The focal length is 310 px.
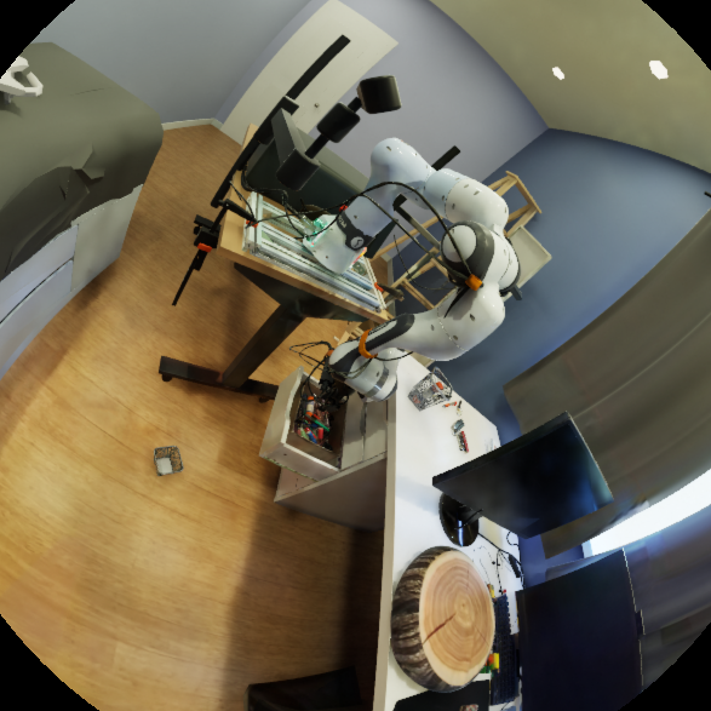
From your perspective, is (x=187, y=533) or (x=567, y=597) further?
(x=187, y=533)

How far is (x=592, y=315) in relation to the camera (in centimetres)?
122.0

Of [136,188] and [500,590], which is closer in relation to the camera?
[500,590]

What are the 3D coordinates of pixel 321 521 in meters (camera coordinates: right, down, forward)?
(-0.160, 0.780, 1.300)

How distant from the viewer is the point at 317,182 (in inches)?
35.95

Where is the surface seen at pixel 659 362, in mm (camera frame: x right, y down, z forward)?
(1133, 39, 751)

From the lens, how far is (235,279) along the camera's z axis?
1.77 meters

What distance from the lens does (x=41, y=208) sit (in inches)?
17.85

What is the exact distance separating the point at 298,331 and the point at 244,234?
1.23 metres

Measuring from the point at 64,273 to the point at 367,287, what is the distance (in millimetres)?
1179

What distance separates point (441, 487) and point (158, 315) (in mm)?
1382

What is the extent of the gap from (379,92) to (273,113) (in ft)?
1.13

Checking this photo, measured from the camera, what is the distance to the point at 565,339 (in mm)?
1309

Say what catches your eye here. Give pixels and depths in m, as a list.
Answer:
- large black monitor (562, 612): 0.550 m
- mesh bin (411, 395): 0.975 m
- wood slice (433, 588): 0.495 m
- open drawer (277, 437): 0.885 m

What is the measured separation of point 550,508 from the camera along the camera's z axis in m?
0.65

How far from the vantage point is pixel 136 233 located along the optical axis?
1349 millimetres

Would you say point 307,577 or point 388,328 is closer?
point 388,328

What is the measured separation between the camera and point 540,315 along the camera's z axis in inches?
59.72
